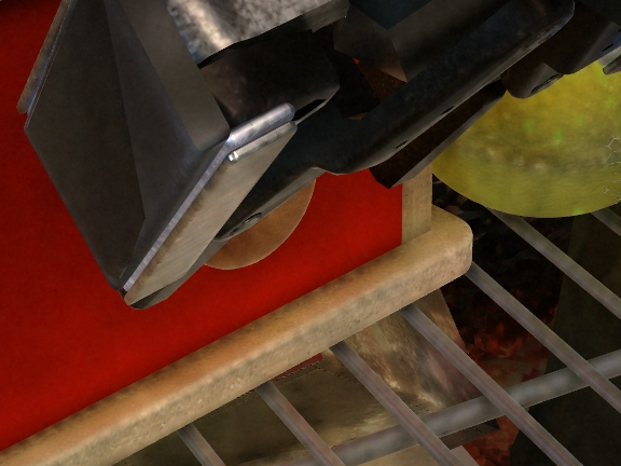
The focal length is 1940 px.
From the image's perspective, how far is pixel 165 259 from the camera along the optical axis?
0.851ft

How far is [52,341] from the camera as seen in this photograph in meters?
0.355

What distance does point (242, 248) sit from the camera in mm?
349

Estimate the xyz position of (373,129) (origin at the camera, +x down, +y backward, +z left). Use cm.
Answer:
(-1.4, -26.9, -0.9)

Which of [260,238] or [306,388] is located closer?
[260,238]

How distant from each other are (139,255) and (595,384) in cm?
15.4

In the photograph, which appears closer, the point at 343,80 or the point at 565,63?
the point at 343,80

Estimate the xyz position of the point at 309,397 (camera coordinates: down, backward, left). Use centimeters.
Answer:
(6.3, -74.0, 0.0)

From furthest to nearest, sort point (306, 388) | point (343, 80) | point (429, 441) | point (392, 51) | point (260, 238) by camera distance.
point (306, 388) → point (429, 441) → point (260, 238) → point (343, 80) → point (392, 51)

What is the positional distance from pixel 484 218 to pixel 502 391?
0.677 meters

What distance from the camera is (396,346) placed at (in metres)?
0.768

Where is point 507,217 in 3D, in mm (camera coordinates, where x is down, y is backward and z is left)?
(-4, -447, -45)

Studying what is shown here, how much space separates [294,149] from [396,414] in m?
0.119

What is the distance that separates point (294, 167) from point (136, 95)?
4.7cm

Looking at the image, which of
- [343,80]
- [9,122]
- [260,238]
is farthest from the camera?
[260,238]

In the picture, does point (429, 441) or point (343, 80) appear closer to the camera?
point (343, 80)

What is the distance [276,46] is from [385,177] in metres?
0.130

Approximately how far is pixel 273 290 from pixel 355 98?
121 mm

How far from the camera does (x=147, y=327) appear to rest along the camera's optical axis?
0.371m

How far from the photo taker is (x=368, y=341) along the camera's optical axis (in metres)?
0.750

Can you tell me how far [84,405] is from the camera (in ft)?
1.204

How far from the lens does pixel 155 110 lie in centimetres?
23.1

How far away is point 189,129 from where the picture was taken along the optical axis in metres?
0.224
